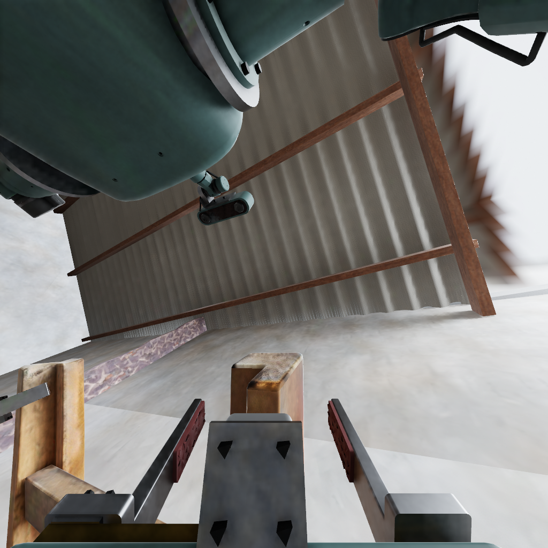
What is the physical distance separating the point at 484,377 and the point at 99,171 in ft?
4.252

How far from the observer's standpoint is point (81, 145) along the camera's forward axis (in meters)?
0.268

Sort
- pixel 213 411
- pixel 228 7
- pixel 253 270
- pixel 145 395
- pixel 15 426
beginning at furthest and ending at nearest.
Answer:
pixel 253 270 → pixel 145 395 → pixel 213 411 → pixel 15 426 → pixel 228 7

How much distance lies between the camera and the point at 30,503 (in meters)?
0.240

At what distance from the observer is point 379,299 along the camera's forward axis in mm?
1613

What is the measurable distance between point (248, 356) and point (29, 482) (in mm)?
356

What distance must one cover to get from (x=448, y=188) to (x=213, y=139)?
1.520 metres

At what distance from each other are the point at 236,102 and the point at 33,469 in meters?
0.548

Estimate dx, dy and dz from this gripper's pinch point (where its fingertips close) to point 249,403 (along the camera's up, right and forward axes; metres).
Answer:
(0.023, -0.009, -0.025)

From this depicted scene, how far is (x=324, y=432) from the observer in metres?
0.684

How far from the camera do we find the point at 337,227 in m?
1.693

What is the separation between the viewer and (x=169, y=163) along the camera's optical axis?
0.300m

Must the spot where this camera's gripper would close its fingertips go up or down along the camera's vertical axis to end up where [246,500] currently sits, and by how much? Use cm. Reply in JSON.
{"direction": "up", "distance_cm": 3.9}

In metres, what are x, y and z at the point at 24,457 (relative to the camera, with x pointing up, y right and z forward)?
(-0.245, -0.333, 0.260)

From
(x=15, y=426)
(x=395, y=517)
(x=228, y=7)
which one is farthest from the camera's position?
(x=15, y=426)

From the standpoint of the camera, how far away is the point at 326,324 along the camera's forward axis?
5.404 feet

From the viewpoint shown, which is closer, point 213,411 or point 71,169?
point 71,169

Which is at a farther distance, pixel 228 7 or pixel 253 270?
pixel 253 270

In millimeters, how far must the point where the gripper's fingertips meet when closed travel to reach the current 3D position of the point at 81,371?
351

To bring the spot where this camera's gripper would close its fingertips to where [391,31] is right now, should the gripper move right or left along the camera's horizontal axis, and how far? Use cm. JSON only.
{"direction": "right", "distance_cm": 12.5}

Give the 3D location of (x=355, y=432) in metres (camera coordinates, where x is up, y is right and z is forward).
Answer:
(-0.090, 0.046, 0.110)

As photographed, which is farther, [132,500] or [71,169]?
[71,169]

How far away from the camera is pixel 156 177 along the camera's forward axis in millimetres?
325

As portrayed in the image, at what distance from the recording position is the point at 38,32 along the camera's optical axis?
0.169 meters

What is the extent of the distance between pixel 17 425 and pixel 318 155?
2.057 m

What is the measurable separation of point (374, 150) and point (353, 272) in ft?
3.283

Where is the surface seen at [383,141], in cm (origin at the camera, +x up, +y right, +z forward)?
(104.4, 86.0, 153.3)
